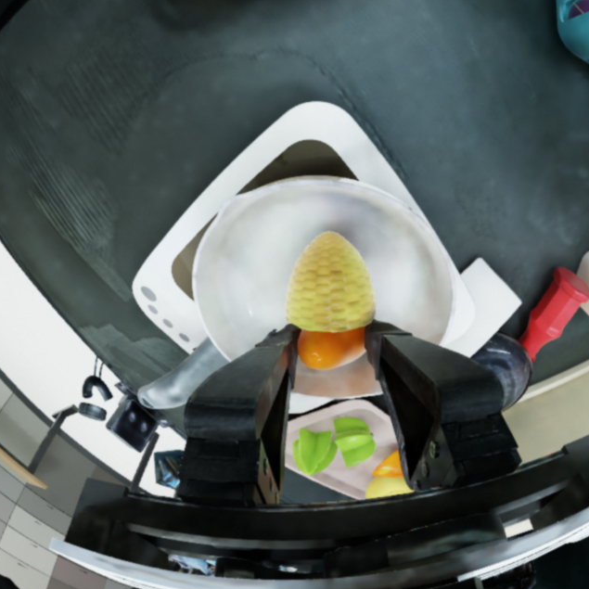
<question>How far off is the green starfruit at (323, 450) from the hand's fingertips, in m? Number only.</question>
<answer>0.179</answer>
